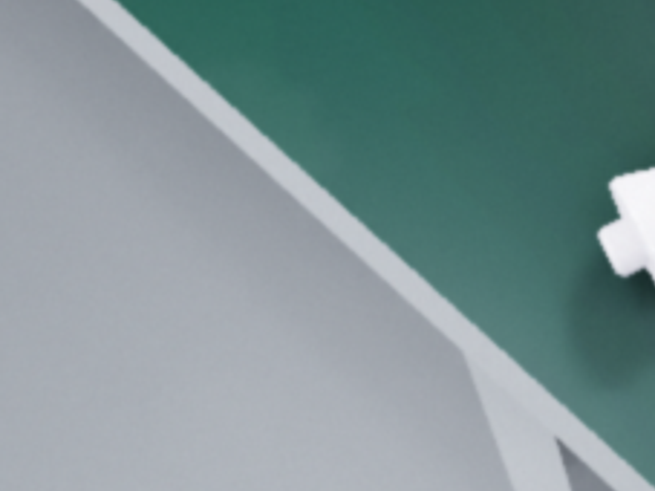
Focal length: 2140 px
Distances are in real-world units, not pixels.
Q: The spot at pixel x=292, y=287 is how far from the spot at pixel x=249, y=359? Use a full sentence.
A: Measured point to point, the spot at pixel x=249, y=359 and the spot at pixel x=292, y=287 are 0.05 metres apart.
Q: The spot at pixel x=494, y=472 is how far from the spot at pixel x=367, y=379? Use a full sentence.
A: Measured point to point, the spot at pixel x=367, y=379 and the spot at pixel x=494, y=472 are 0.10 metres apart.
Q: The spot at pixel x=321, y=327 is how far from the spot at pixel x=457, y=478? Use a full sentence.
A: Measured point to point, the spot at pixel x=457, y=478 and the spot at pixel x=321, y=327 are 0.13 metres apart.
